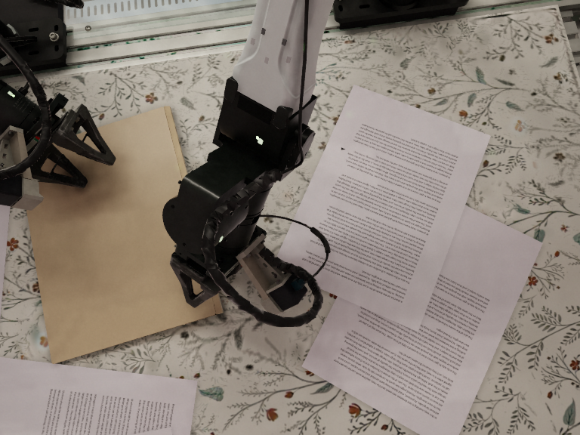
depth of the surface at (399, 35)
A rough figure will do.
The camera is 65 cm from the surface at (399, 35).
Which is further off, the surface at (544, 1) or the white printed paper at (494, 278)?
Farther: the surface at (544, 1)
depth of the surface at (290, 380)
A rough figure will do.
The depth is 55 cm.
